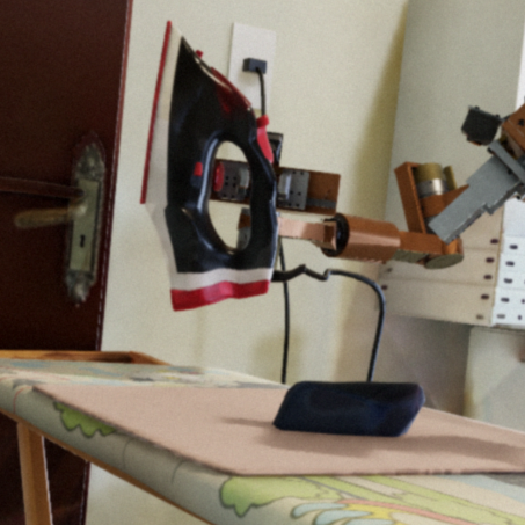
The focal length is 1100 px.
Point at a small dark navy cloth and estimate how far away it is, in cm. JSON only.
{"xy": [315, 398], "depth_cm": 81.1}
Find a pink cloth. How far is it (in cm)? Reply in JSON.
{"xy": [226, 437], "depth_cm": 74.1}
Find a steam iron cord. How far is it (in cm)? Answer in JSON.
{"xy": [381, 313], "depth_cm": 114.1}
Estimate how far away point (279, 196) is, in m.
1.094
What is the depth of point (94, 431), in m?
0.779
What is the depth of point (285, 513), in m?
0.567
